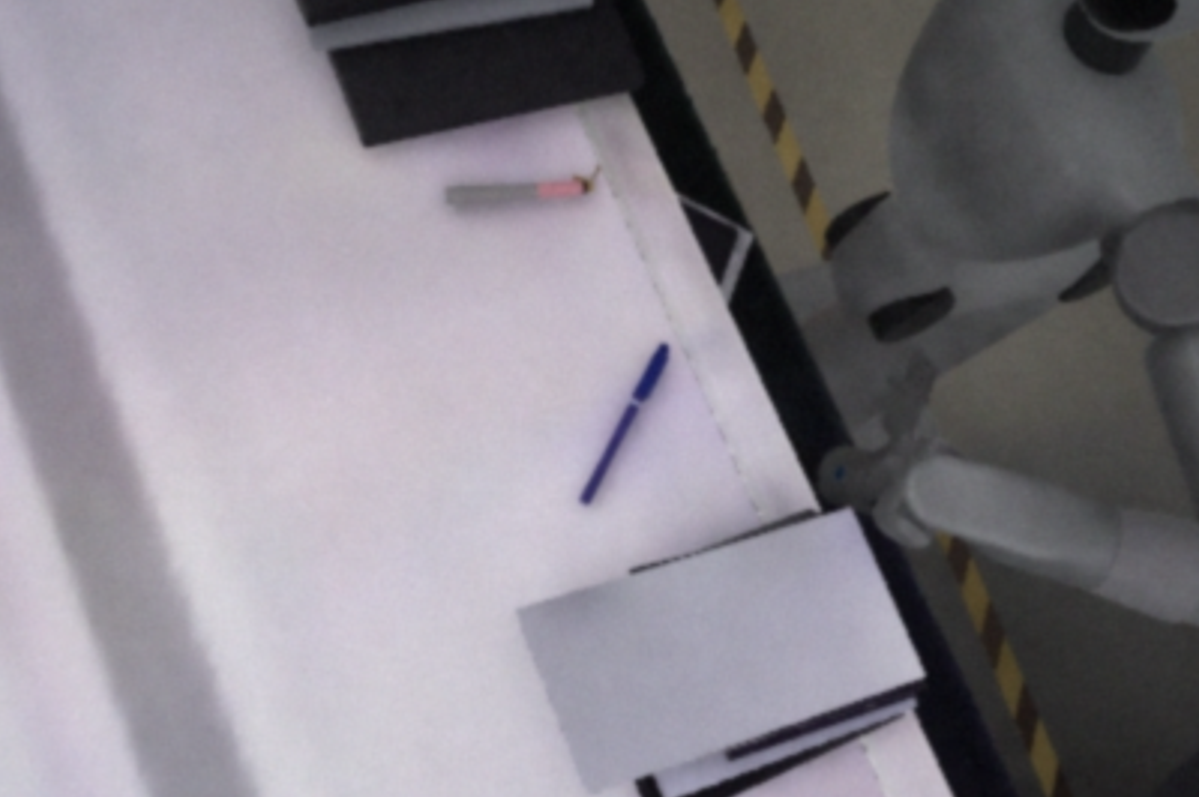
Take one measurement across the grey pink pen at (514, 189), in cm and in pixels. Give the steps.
True size ≈ 12.0 cm
Edges: (443, 200), (592, 179)
Apparent size = √((592 - 443)² + (200 - 179)²) = 150 px
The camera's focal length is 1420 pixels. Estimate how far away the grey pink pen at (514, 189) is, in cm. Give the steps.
Depth = focal length × true size / apparent size = 1420 × 12.0 / 150 = 113.6 cm
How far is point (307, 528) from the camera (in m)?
0.98
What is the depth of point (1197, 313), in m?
1.24
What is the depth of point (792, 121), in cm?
277.4
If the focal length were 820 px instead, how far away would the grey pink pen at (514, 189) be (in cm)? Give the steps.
Depth = focal length × true size / apparent size = 820 × 12.0 / 150 = 65.6 cm
